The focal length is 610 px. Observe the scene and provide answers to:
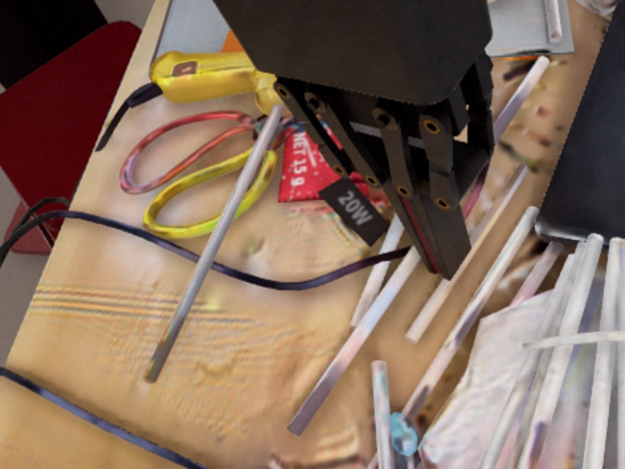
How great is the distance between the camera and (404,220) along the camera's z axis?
0.29 meters

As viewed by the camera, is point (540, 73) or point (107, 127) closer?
point (540, 73)

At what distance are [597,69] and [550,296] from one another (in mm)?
136

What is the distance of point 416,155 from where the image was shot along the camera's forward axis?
25.4 centimetres

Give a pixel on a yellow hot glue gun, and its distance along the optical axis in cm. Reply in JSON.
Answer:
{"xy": [223, 70], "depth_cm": 39.3}

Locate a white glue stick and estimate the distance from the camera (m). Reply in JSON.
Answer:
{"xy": [423, 395], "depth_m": 0.289}

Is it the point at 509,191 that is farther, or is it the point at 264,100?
the point at 264,100

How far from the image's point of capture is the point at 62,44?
969mm

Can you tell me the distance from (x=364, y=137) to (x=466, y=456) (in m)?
0.15

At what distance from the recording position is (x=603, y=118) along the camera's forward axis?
1.041 feet

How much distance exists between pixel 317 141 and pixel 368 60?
3.20 inches

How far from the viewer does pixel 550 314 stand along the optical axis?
0.925ft

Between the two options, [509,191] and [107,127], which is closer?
[509,191]

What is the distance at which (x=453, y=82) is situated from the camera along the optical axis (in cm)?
18.7

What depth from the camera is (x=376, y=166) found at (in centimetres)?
25.7

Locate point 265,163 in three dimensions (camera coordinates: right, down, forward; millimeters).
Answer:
(-29, -43, 373)

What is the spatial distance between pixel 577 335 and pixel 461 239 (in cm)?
7.6

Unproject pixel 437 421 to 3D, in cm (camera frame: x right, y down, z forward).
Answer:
(5.7, 8.5, 27.2)

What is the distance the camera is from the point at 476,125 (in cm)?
23.5
